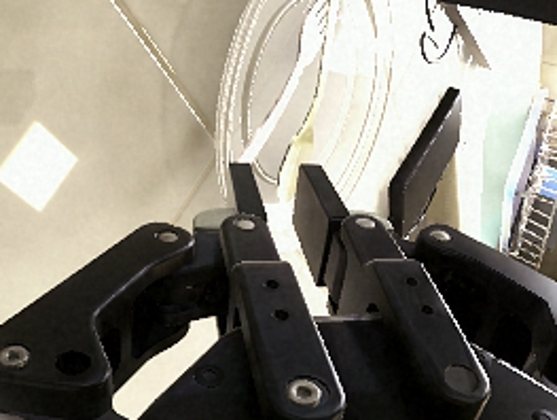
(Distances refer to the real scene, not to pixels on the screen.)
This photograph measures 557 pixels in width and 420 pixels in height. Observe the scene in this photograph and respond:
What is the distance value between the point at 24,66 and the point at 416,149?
411 millimetres

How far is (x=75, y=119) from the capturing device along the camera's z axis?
0.19 metres

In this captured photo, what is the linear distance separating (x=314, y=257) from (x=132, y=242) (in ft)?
0.18

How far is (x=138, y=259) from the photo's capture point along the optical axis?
0.11m

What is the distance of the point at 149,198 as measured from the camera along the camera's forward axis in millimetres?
238

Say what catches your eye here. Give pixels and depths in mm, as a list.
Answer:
- plastic fork (316, 35): 298 mm

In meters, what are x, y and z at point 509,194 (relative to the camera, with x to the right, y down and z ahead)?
(0.527, -0.027, 1.184)

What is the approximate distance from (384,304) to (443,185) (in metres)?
0.67

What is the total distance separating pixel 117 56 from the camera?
195 millimetres

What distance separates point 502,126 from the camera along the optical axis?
4.354 ft

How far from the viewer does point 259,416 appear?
0.266ft

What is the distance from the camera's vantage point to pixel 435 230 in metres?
0.13

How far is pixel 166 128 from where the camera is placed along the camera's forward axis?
23.2 cm

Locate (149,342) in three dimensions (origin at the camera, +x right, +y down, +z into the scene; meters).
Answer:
(-0.028, 0.030, 0.120)
